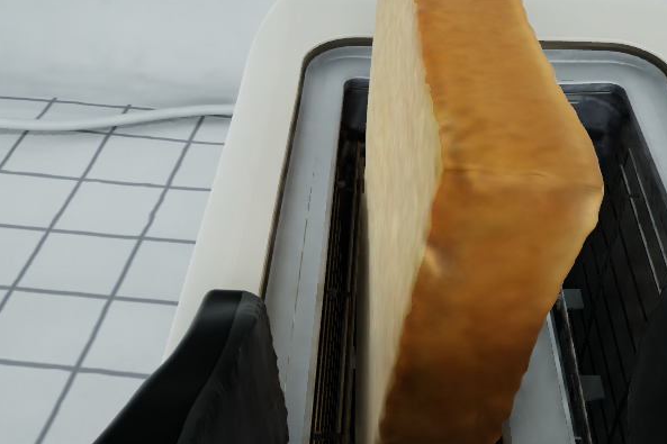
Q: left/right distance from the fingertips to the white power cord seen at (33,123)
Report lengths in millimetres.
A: 207 millimetres to the left
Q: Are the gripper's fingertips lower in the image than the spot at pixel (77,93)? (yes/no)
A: Yes
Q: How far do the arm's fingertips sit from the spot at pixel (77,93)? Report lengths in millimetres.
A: Approximately 435 millimetres
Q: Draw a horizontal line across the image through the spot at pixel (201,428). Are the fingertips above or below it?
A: Above
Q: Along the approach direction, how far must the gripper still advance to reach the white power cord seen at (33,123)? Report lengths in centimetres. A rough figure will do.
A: Approximately 31 centimetres
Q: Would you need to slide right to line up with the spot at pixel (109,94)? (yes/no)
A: No
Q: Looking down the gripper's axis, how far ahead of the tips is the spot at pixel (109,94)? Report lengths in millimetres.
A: Approximately 357 millimetres
